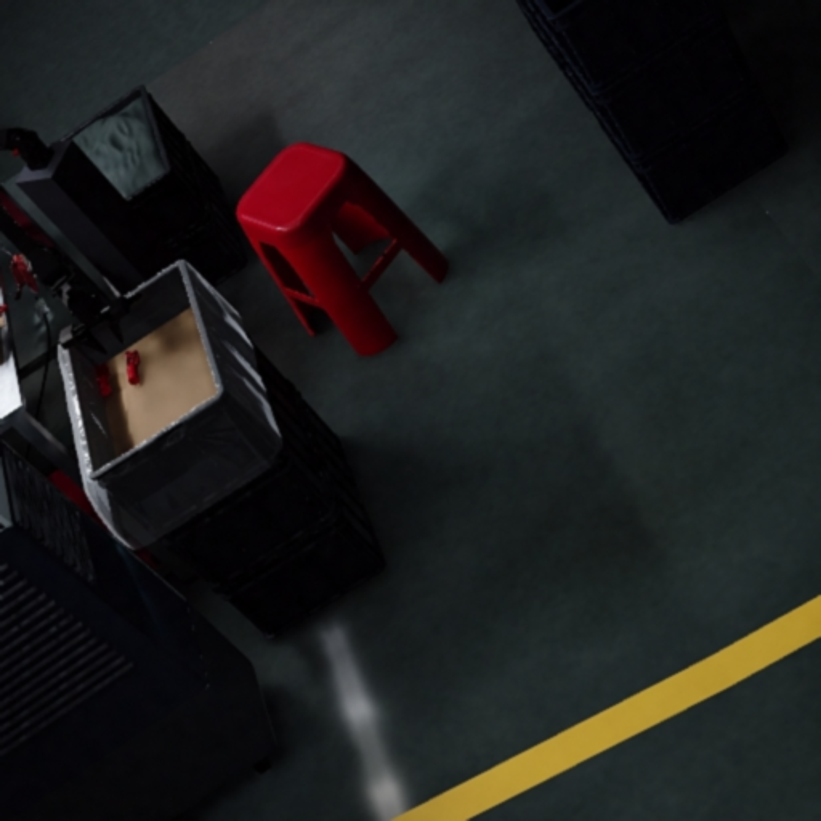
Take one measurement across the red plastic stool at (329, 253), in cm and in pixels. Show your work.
Real size: about 42.0 cm
Endpoints: (285, 296), (389, 197)
Apparent size = sqrt((389 - 285)^2 + (296 - 197)^2) = 144 px
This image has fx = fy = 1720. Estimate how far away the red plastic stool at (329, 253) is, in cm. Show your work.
Depth = focal length * real size / apparent size = 1720 * 42.0 / 144 = 501.7 cm
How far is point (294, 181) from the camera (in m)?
4.617
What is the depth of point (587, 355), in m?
4.368
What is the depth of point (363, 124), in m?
5.477
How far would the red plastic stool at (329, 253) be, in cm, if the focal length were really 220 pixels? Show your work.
Depth = focal length * real size / apparent size = 220 * 42.0 / 144 = 64.2 cm
